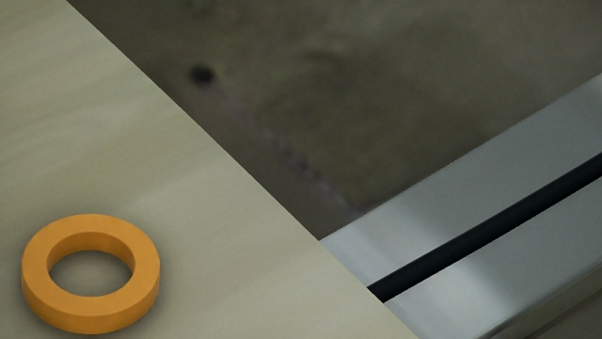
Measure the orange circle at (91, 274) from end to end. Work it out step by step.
Physical span: about 4.2 cm
Opposite edges: (21, 274), (159, 274)
Span in the image = 159 - 21 = 138 px
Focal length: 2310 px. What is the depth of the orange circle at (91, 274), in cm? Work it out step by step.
Distance from the camera = focal length * physical span / span in the image = 2310 * 4.2 / 138 = 70.3 cm
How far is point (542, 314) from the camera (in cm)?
169.9
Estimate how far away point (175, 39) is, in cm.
189.6
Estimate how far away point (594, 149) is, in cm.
181.0
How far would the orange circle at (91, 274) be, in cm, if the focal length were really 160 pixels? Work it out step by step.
Distance from the camera = focal length * physical span / span in the image = 160 * 4.2 / 138 = 4.9 cm
